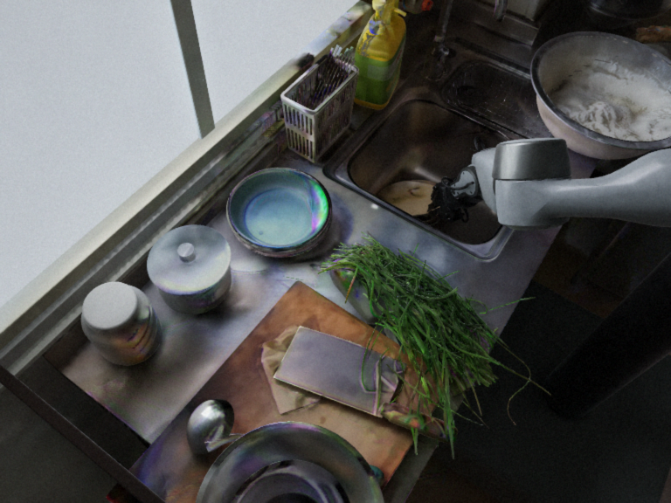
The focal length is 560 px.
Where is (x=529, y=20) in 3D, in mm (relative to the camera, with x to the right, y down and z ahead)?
(497, -590, 1425)

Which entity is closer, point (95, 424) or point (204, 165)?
point (204, 165)

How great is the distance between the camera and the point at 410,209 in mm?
1396

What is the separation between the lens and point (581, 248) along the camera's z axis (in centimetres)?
206.2

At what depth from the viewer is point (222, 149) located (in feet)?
3.532

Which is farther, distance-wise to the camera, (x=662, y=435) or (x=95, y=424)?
(x=662, y=435)

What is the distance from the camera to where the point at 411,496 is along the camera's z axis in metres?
1.569

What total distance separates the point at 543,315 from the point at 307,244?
880 mm

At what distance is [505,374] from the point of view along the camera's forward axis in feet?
4.912

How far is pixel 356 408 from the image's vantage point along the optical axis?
88.0 centimetres

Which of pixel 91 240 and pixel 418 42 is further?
pixel 418 42

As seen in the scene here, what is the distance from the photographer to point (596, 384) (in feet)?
4.125

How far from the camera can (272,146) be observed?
117.4 cm

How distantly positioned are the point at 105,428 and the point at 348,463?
689 mm

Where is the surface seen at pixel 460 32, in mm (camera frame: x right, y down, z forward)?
(334, -583, 1486)

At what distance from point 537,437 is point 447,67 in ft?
3.167

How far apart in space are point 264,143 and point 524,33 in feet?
2.568
